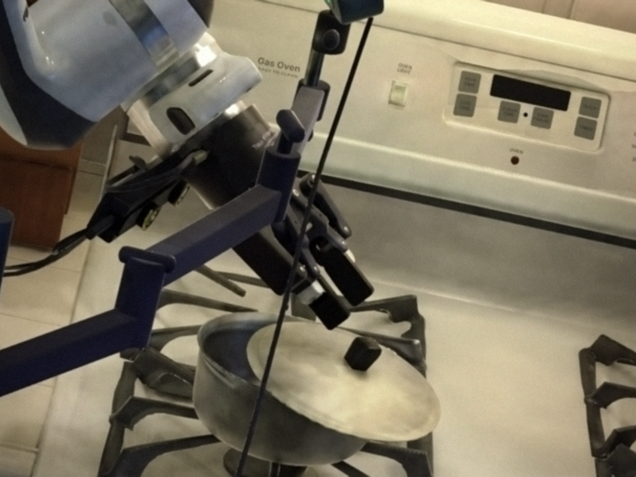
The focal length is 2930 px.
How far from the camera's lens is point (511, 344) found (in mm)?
2635

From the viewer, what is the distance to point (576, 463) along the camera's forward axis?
2.433m

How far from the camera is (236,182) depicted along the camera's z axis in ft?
7.223

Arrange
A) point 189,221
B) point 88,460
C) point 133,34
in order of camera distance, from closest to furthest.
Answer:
point 133,34 < point 88,460 < point 189,221

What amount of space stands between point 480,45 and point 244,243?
50.0 centimetres

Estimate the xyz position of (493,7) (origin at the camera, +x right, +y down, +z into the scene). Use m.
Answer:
(0.158, -0.208, 2.637)

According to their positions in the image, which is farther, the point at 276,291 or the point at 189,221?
the point at 189,221

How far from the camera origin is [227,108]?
218.0cm

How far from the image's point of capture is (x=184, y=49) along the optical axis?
2133 millimetres

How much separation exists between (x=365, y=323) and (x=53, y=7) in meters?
0.616

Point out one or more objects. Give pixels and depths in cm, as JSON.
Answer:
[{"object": "burner grate", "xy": [163, 367], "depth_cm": 239.4}]

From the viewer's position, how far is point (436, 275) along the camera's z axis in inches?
105.84

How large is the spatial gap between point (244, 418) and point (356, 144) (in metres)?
0.439

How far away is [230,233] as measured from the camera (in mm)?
1893

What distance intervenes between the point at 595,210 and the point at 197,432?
1.524ft

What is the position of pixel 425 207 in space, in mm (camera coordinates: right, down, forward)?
(98, -28, 2670)

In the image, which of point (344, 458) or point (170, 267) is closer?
point (170, 267)

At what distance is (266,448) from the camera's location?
223.8 centimetres
